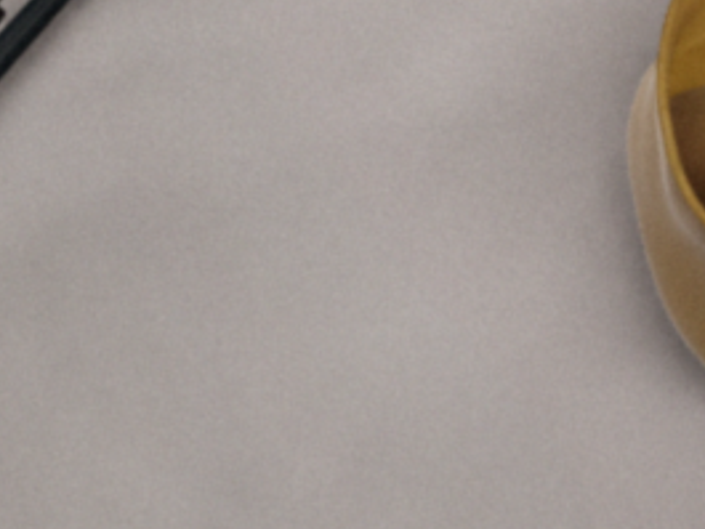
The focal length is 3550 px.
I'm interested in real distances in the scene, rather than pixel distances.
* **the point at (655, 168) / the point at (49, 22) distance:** 14.6 cm.
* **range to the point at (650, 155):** 74.2 cm.
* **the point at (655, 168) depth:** 73.9 cm.
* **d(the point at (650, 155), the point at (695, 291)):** 3.0 cm.
